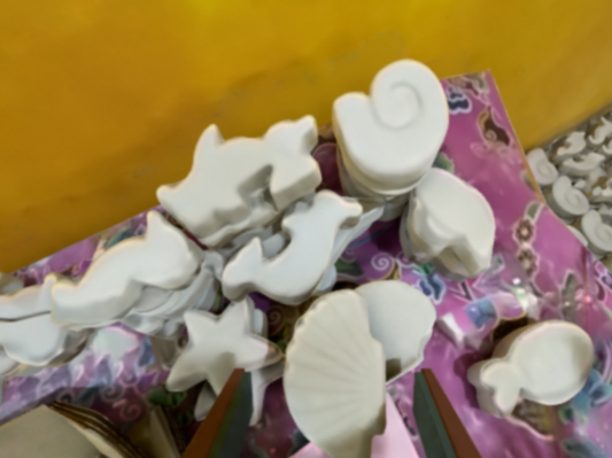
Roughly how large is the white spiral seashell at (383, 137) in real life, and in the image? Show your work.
True size: about 7.3 cm
Opposite edges: (345, 163), (445, 96)
Size in pixels = sqrt((445 - 345)^2 + (163 - 96)^2) = 120 px
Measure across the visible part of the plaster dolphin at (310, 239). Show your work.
True size: about 7.6 cm
Opposite edges: (255, 291), (353, 200)
Size in pixels = sqrt((353 - 255)^2 + (291 - 200)^2) = 134 px
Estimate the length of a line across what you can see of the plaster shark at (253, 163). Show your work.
True size: about 9.5 cm
Opposite edges: (163, 207), (316, 133)
Size in pixels = sqrt((316 - 163)^2 + (207 - 133)^2) = 170 px
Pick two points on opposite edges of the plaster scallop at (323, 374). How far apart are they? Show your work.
True size: about 4.5 cm
Opposite edges: (282, 375), (385, 373)
Size in pixels = sqrt((385 - 282)^2 + (375 - 373)^2) = 103 px
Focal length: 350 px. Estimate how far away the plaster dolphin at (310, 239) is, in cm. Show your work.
Distance = focal length * true size / size in pixels = 350 * 7.6 / 134 = 19.9 cm
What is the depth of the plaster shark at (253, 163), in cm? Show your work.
Distance = focal length * true size / size in pixels = 350 * 9.5 / 170 = 19.6 cm
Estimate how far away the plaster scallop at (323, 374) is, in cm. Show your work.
Distance = focal length * true size / size in pixels = 350 * 4.5 / 103 = 15.3 cm
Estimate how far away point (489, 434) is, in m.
0.21
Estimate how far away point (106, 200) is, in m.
0.31
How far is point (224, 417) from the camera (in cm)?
11.9
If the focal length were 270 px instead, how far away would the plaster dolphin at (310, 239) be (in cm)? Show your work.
Distance = focal length * true size / size in pixels = 270 * 7.6 / 134 = 15.3 cm
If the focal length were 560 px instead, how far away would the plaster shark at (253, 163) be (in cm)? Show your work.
Distance = focal length * true size / size in pixels = 560 * 9.5 / 170 = 31.3 cm
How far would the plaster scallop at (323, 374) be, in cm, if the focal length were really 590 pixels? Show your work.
Distance = focal length * true size / size in pixels = 590 * 4.5 / 103 = 25.8 cm
